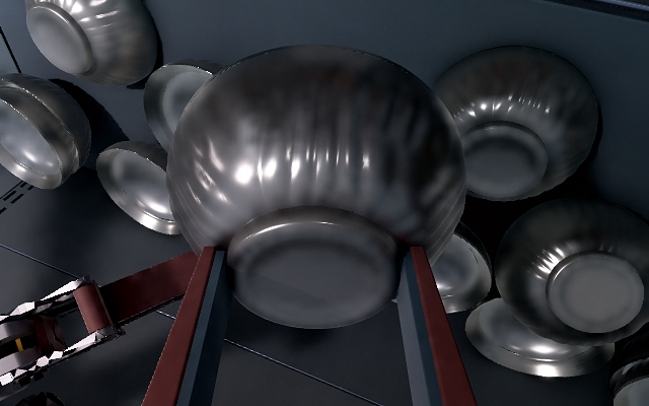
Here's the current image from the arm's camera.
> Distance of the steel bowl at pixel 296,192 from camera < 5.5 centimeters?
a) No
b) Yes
a
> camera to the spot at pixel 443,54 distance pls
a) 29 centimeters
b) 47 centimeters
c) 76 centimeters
a
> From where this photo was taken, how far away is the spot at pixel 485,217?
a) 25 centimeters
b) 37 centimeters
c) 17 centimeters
b
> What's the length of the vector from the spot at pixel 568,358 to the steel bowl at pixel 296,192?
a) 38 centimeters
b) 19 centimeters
a
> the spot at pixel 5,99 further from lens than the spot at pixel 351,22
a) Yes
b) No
a
